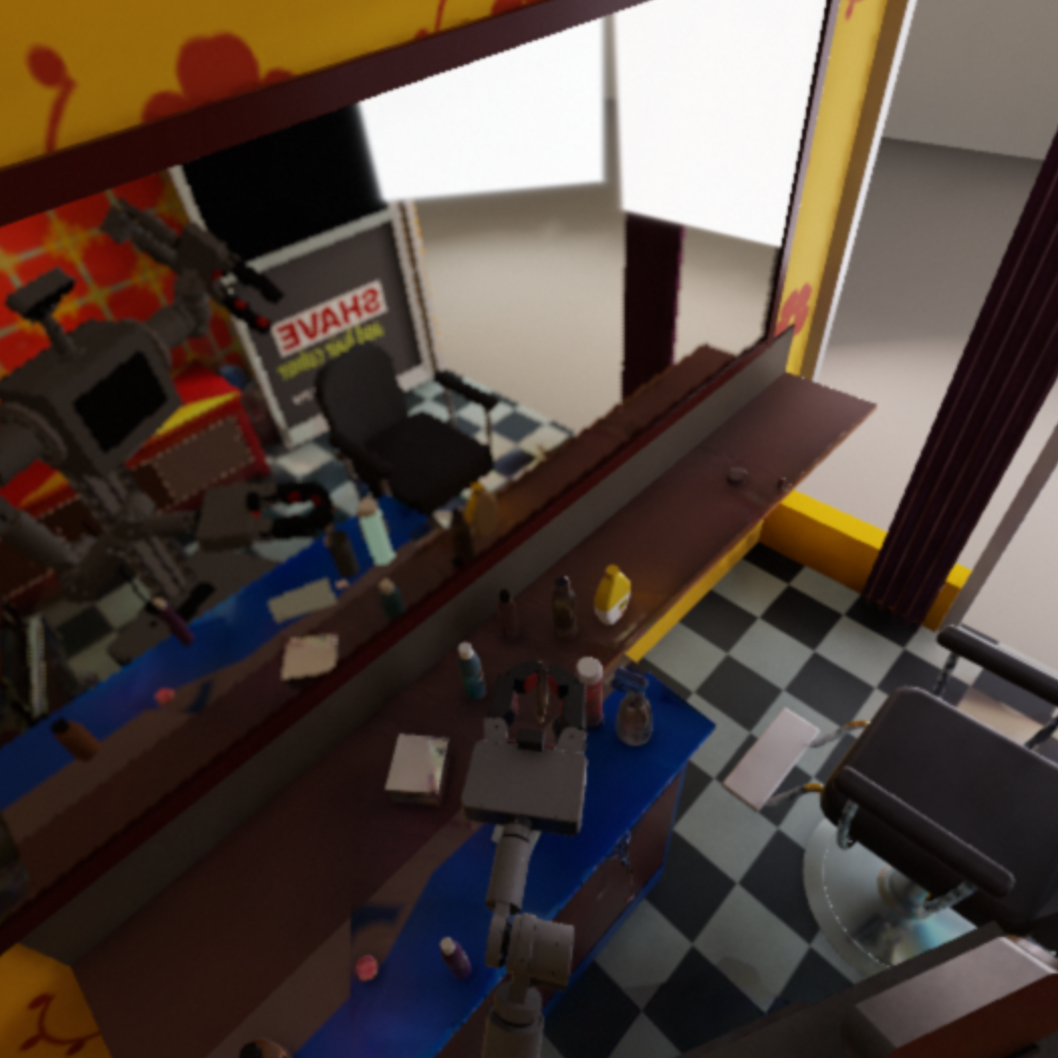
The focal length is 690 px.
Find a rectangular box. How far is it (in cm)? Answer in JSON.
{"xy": [432, 756], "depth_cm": 134.4}
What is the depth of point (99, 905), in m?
1.183
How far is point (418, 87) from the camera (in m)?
0.893
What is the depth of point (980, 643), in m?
1.582
